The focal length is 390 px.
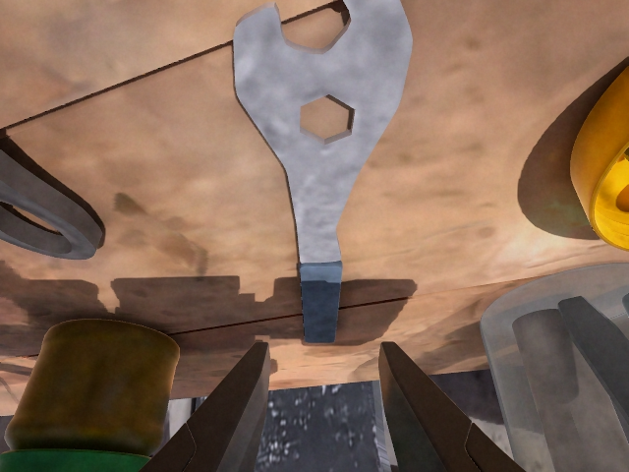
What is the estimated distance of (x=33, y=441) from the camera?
17.6 cm

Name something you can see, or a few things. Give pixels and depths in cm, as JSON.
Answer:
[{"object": "small jar", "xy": [87, 368], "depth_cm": 19.2}, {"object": "flat wrench", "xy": [269, 88], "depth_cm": 9.3}, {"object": "scissors", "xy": [36, 239], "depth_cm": 13.8}]

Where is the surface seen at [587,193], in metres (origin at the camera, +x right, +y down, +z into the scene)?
(0.075, -0.012, 0.106)

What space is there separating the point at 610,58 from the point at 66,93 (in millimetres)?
132

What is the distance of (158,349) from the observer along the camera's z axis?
217 millimetres

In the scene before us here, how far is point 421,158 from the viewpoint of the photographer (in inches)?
4.57

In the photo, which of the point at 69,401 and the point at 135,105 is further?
the point at 69,401

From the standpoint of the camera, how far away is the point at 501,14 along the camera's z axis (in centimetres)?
8.2

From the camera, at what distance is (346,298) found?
19.2 centimetres

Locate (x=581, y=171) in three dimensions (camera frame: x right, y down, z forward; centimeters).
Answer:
(7.4, -1.8, 10.8)

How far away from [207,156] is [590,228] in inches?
5.52

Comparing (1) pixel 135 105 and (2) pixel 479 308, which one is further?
(2) pixel 479 308

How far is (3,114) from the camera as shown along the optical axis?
10.3 cm

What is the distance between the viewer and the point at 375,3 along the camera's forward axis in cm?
7.8

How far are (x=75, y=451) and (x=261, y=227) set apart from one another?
13.6cm

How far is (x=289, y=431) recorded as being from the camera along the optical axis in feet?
1.236

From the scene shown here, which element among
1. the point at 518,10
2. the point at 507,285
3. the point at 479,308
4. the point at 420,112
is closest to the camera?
the point at 518,10

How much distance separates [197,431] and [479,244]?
123 millimetres
